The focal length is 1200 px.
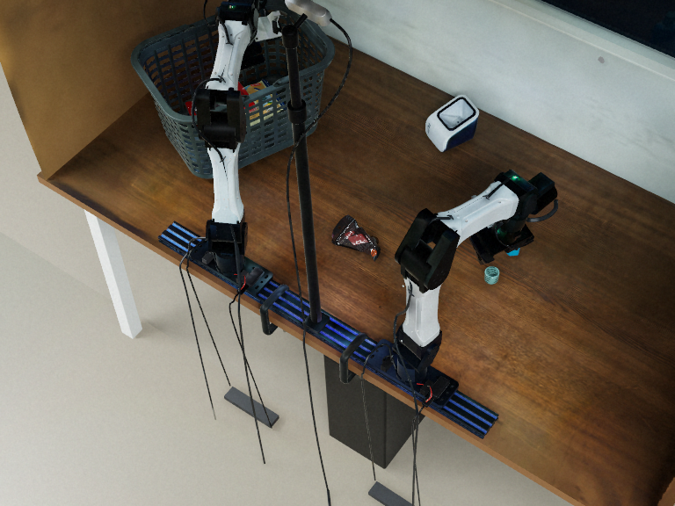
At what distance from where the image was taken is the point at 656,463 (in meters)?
2.441

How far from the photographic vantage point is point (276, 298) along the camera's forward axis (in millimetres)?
2671

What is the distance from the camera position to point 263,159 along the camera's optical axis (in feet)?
9.758

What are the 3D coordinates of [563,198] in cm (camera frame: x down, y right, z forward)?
(-13.1, 54.2, 287.2)

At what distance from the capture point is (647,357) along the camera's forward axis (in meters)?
2.595

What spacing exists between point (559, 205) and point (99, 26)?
3.857 feet

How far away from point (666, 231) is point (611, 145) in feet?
0.794

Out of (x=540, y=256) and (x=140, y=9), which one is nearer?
(x=540, y=256)

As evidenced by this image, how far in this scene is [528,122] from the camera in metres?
2.978

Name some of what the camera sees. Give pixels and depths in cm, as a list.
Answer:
- grey plastic basket (200,163): 285.4 cm
- white barcode scanner (459,110): 297.5 cm

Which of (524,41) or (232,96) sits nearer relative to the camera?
(232,96)

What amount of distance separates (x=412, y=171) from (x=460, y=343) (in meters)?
0.510

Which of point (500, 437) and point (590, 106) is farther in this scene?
point (590, 106)

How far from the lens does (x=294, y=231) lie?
2.833 metres

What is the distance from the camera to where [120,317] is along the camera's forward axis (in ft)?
11.434

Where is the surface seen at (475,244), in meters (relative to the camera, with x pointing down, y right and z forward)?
(-0.017, 0.288, 2.492)

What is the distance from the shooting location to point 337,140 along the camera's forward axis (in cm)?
300.5

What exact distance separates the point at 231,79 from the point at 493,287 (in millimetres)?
763
